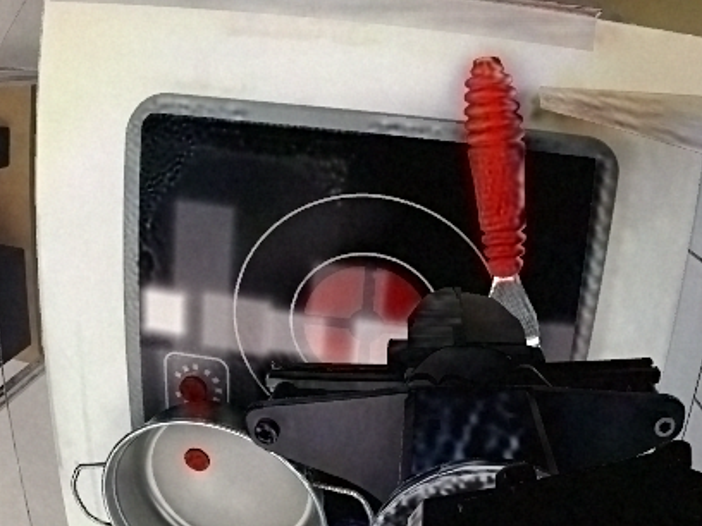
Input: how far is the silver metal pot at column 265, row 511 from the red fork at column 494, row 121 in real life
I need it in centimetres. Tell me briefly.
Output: roughly 20.3 cm
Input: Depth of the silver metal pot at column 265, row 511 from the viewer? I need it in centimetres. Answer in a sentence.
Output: It's 30.1 cm away.
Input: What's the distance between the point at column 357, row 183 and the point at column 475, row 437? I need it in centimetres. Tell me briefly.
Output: Estimated: 14.5 cm.
